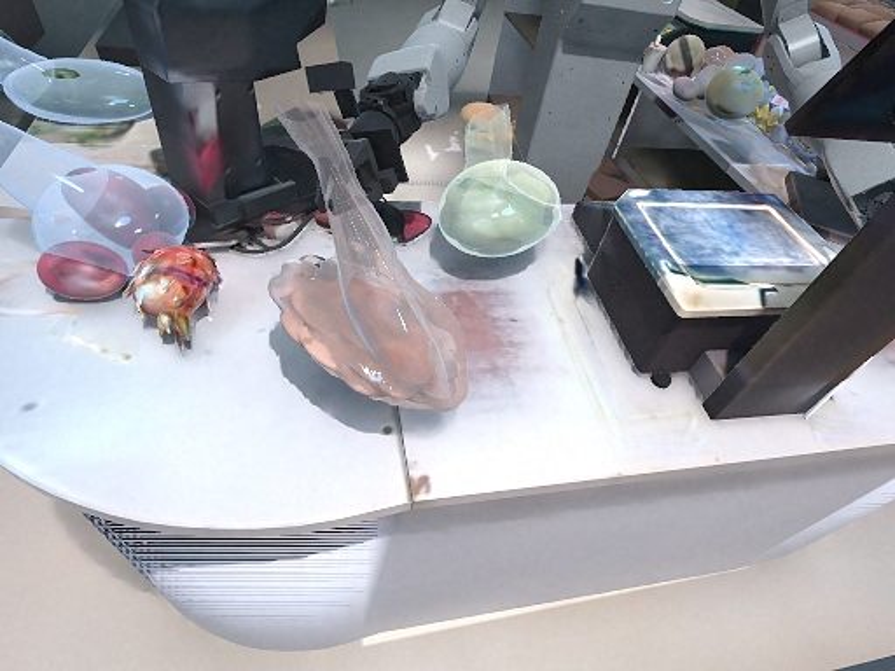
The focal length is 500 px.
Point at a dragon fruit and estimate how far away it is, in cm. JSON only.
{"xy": [180, 269], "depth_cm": 68.2}
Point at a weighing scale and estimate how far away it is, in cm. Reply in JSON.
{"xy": [682, 233], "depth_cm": 78.1}
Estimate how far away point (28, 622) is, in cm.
110.6
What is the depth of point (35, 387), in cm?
62.0
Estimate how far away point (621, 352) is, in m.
0.807
